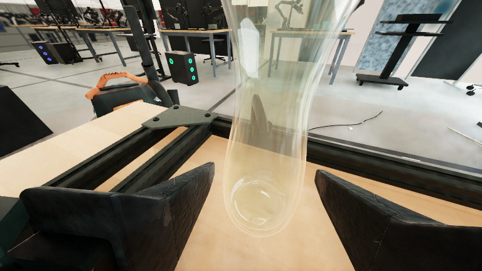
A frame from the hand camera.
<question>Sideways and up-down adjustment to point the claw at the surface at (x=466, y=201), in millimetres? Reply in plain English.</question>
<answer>Move 166 mm right and 27 mm down.</answer>
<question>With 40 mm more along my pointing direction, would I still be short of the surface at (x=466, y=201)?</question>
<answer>No</answer>
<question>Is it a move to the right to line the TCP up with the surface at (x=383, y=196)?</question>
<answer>Yes</answer>
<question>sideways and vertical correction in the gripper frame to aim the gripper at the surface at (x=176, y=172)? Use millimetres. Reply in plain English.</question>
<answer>Move the gripper 86 mm left and 22 mm down.</answer>
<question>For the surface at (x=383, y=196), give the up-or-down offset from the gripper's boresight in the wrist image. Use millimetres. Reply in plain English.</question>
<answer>Offset is 31 mm down.</answer>
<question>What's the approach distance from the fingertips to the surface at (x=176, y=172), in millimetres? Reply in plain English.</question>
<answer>Roughly 30 mm.</answer>
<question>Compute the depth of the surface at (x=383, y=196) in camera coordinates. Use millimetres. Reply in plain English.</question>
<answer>Its depth is about 130 mm.</answer>
